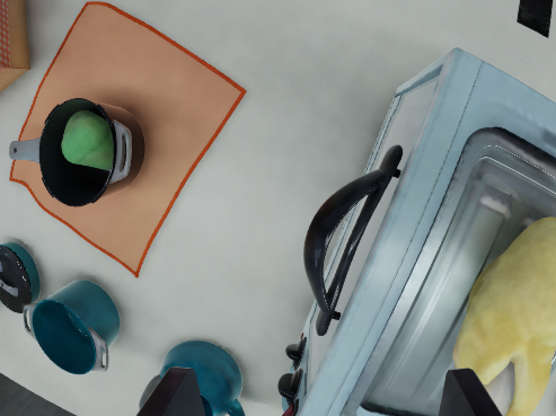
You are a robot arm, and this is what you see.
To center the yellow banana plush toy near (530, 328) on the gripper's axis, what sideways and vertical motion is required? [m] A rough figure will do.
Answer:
0.11 m right, 0.02 m down.
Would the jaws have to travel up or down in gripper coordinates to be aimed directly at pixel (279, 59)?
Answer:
Up.
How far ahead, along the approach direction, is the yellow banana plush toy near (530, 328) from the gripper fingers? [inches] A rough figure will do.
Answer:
About 3 in.
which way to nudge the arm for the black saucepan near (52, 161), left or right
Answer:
Left.
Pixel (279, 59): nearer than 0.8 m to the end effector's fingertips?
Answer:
Yes.
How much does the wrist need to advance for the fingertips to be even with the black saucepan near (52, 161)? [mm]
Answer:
About 253 mm.
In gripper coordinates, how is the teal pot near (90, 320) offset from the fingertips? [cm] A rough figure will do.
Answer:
29 cm left, 12 cm down, 26 cm forward.
